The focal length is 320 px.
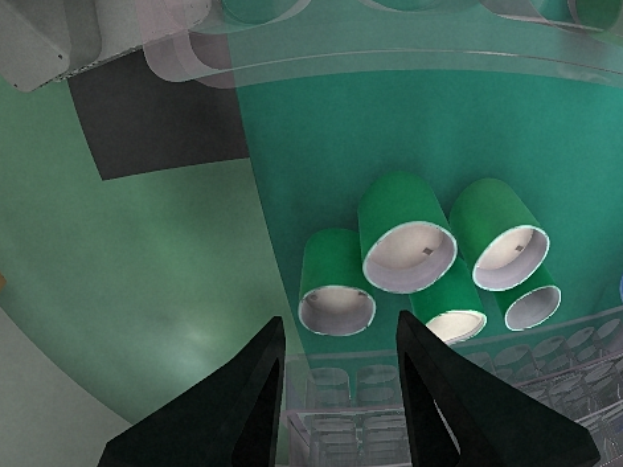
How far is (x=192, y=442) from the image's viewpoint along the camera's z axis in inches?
1.77

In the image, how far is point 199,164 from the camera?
954 mm

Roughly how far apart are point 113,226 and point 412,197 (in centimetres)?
135.3

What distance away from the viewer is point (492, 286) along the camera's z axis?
0.340 feet

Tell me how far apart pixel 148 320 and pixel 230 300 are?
23.25 inches

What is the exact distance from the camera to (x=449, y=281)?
0.397 ft

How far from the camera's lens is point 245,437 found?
0.277 ft

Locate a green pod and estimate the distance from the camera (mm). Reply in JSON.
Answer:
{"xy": [425, 241], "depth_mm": 103}

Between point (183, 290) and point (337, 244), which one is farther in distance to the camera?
point (183, 290)

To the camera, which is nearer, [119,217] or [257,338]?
[257,338]

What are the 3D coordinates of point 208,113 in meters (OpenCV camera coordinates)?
(-0.303, -0.341, 0.841)

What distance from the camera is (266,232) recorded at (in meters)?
1.10

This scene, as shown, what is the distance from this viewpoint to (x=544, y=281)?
103 millimetres

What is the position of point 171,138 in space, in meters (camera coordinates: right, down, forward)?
(-0.440, -0.289, 0.894)

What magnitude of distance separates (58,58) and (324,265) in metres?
0.68

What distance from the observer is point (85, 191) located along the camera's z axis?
1043mm

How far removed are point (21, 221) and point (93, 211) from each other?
62.4cm

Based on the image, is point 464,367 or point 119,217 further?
point 119,217
